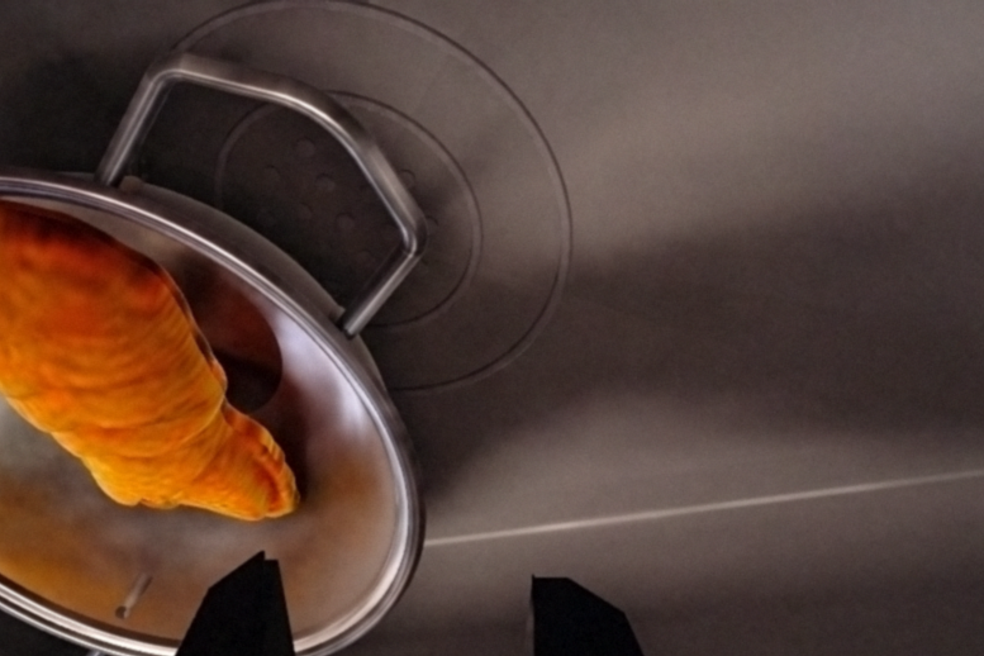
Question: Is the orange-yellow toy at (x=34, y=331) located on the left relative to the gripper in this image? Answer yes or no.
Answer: Yes.

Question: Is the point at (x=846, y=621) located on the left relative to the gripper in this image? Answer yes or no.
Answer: No.

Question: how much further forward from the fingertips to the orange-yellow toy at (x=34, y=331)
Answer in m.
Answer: 0.020

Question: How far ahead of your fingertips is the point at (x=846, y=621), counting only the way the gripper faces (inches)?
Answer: 0.6

